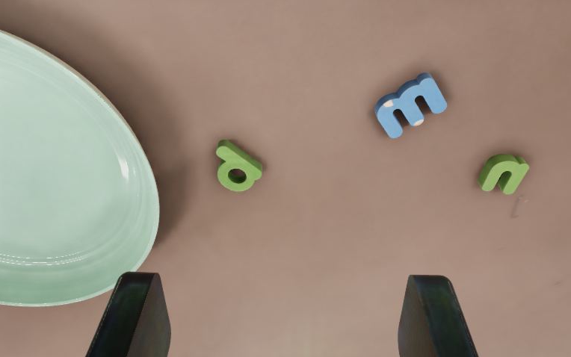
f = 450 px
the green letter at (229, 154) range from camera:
270 millimetres
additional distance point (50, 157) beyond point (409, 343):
182 millimetres
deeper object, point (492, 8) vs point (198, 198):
point (198, 198)
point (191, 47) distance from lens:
241 millimetres
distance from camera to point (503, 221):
315 millimetres
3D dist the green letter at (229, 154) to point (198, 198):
47 millimetres
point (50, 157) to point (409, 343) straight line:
249 millimetres
